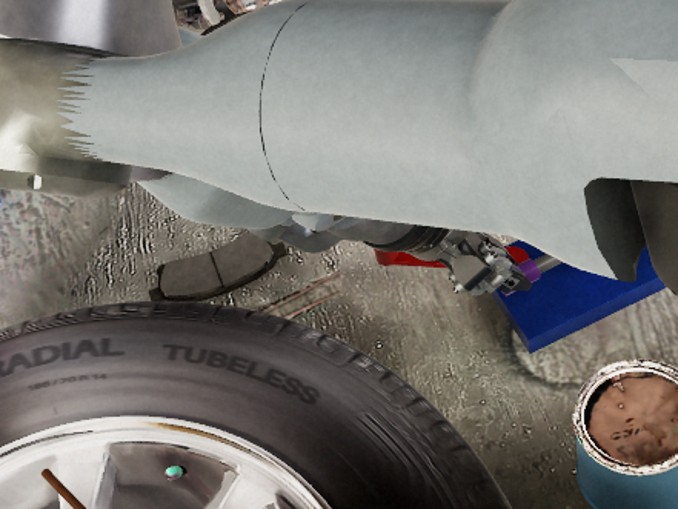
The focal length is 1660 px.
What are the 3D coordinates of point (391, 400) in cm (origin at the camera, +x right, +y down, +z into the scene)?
(3.7, 10.4, 117.8)

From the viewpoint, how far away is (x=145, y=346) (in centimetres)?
122.9

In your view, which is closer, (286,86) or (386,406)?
(286,86)

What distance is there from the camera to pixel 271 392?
1193 millimetres

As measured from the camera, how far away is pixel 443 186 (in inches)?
23.99

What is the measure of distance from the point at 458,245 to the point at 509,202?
0.640 m

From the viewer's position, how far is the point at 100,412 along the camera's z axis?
3.978 feet

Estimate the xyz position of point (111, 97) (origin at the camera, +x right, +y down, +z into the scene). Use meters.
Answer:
(-0.094, -0.065, 0.690)

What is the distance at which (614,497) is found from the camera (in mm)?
1260

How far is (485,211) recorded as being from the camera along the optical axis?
60.8 centimetres

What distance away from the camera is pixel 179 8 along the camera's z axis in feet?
4.147

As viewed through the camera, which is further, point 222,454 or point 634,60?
point 222,454

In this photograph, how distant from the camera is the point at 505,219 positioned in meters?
0.603

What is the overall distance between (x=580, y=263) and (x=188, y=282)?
0.907m

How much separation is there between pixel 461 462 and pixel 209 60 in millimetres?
548

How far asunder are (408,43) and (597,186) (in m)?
0.094

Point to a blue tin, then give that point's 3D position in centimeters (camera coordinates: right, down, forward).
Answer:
[660, 417], at (24.3, 12.3, 125.4)

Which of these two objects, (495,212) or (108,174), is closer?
(495,212)
